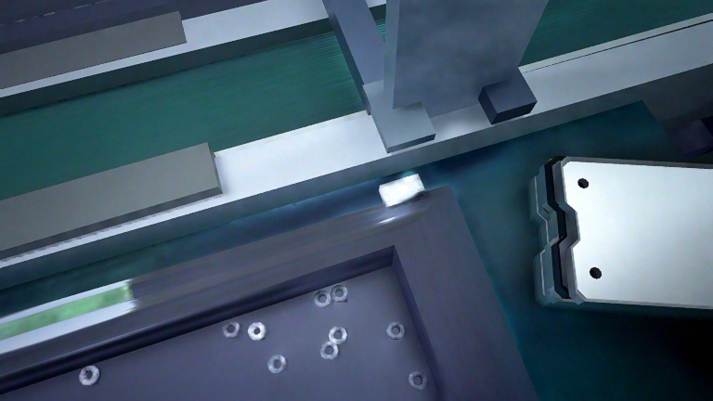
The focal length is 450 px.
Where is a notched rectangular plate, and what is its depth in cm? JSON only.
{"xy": [566, 233], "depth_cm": 15.7}
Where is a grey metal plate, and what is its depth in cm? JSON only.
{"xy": [631, 252], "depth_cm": 15.0}
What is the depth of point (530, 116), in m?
0.18
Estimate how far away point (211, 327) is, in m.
0.16
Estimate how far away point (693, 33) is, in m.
0.20
